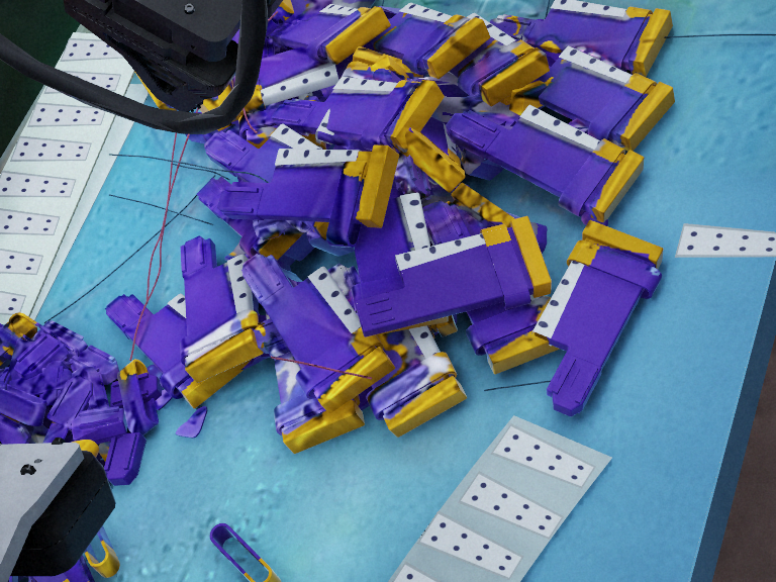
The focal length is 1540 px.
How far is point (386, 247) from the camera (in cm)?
67.7
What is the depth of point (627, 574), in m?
0.586
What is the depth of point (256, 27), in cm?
37.6
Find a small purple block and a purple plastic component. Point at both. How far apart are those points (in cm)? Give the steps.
Small purple block: pixel (119, 458), depth ≈ 69.7 cm
Purple plastic component: pixel (514, 275), depth ≈ 65.6 cm
Gap across the image ≈ 19.4 cm
Depth gap = 69.7 - 65.6 = 4.1 cm
Total distance = √(gap across the image² + depth gap²) = √(19.4² + 4.1²) = 19.8 cm
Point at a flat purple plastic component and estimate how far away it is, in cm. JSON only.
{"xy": [376, 120], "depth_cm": 70.4}
